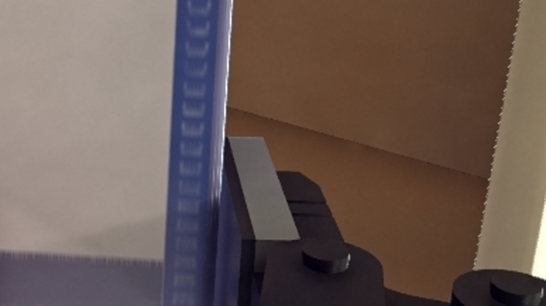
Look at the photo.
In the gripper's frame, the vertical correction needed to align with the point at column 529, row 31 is 1.8cm down.
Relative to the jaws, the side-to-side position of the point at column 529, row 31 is 12.3cm to the right.
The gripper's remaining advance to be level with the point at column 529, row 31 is 16.9cm.
